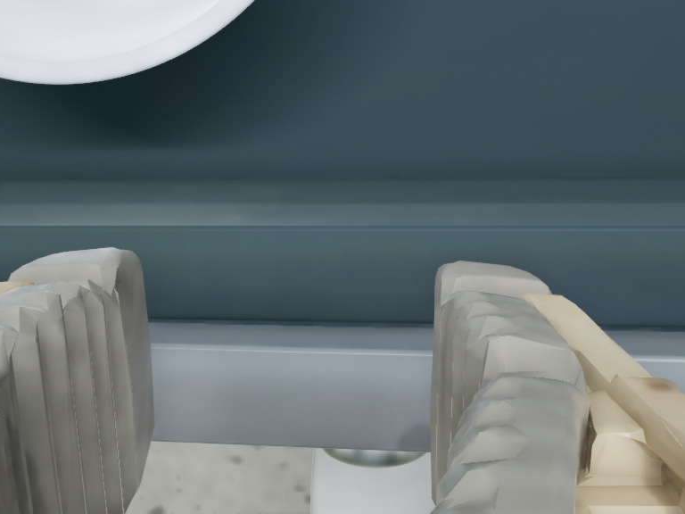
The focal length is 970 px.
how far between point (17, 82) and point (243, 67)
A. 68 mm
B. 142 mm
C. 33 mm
A. 68 mm

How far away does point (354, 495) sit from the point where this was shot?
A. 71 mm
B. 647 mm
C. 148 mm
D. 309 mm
B. 647 mm

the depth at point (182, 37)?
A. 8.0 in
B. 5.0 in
A. 8.0 in

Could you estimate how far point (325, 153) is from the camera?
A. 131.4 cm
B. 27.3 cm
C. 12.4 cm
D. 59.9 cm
B. 27.3 cm

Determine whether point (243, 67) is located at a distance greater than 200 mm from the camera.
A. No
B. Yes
B. Yes

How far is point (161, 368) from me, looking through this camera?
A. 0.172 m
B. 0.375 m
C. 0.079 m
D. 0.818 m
A. 0.172 m

